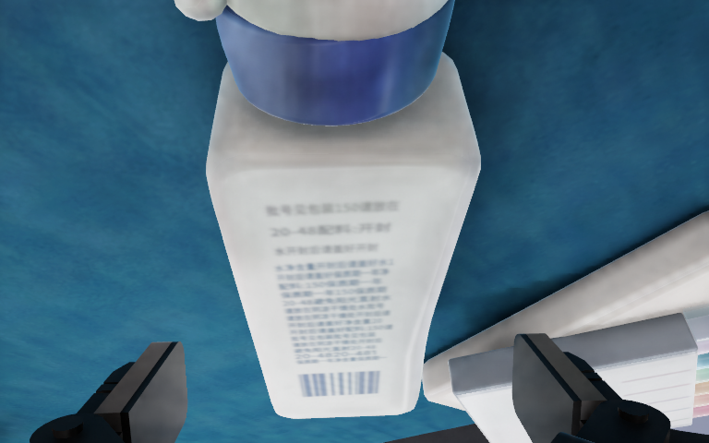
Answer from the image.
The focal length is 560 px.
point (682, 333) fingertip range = 13.9 cm
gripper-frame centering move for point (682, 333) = 12.6 cm to the right, 1.6 cm down
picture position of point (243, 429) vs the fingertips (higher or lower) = lower
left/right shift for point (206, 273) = 5.6 cm to the left
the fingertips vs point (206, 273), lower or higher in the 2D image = lower
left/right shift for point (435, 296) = 2.5 cm to the right
